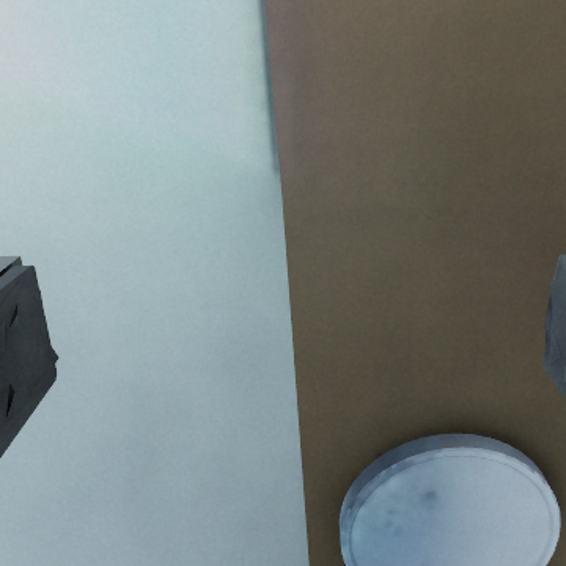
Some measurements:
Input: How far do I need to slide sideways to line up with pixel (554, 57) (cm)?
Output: 4 cm right
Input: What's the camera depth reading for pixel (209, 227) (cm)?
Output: 11 cm
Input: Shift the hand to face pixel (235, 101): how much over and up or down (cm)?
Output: 1 cm left / 2 cm up
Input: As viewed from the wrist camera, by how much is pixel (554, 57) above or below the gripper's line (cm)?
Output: 3 cm up
